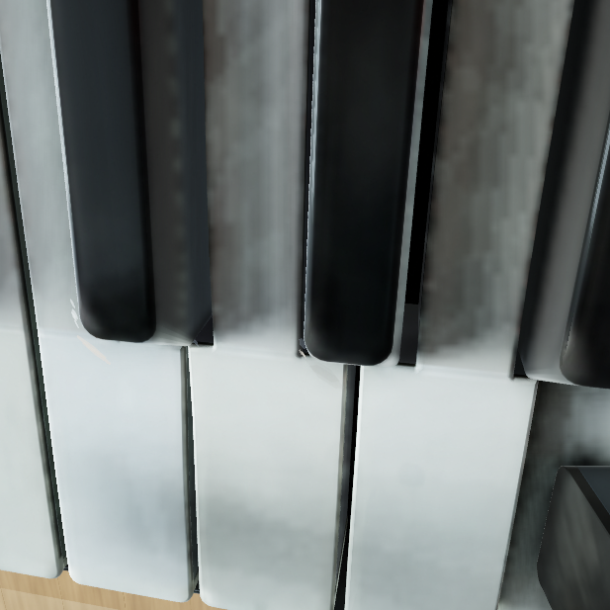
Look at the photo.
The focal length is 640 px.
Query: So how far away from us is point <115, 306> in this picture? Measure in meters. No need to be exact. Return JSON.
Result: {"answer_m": 0.07}
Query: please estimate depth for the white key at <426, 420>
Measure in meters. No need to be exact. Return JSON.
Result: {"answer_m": 0.09}
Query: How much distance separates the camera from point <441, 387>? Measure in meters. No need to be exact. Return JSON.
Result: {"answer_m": 0.08}
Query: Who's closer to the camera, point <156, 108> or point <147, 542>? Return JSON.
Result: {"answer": "point <156, 108>"}
